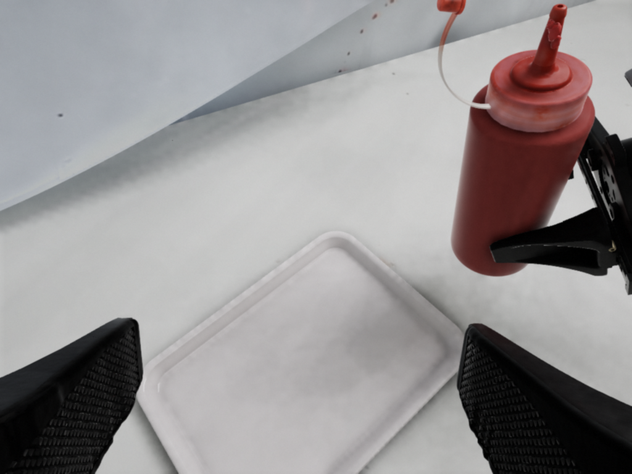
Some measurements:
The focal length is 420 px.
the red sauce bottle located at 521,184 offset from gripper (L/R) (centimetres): right 13.4
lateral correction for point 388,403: right
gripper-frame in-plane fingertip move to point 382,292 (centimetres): right 7.5, down 11.8
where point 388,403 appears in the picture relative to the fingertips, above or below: below
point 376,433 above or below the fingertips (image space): below
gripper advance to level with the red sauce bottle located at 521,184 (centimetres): 15.1
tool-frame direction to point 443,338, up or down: down
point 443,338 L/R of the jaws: right
